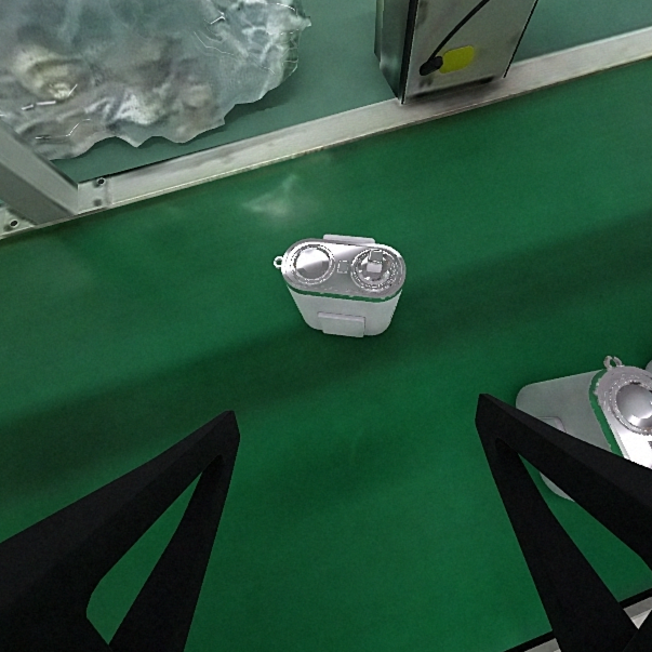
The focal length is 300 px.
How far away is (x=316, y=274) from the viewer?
17.0cm

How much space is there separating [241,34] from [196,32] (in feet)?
0.143

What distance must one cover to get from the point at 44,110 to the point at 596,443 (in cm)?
52.2

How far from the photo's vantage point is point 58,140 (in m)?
0.307

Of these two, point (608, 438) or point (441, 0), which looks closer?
point (608, 438)

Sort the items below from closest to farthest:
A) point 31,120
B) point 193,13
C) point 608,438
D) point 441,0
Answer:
point 608,438 < point 441,0 < point 193,13 < point 31,120

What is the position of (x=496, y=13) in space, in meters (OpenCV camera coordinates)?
(0.158, -0.286, 0.237)

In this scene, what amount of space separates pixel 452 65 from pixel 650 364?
1.047ft

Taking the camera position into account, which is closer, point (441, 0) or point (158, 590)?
point (158, 590)

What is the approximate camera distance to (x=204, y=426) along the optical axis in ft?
0.325

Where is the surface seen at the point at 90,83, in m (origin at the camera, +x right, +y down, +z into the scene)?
(-0.229, -0.243, 0.292)

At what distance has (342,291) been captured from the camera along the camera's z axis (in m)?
0.165

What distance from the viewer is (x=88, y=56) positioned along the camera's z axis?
0.255 meters

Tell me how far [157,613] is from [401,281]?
0.501ft

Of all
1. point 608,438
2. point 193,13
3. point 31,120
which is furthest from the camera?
point 31,120

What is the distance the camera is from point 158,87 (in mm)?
268

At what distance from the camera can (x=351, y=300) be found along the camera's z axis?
169 millimetres

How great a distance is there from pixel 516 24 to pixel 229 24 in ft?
0.888

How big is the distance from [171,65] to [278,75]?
0.095 meters

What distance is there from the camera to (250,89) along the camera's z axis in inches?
11.42

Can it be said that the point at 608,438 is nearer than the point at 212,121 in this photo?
Yes

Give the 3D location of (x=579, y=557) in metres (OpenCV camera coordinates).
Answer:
(0.065, 0.057, 0.075)

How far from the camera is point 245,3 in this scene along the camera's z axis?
259 millimetres
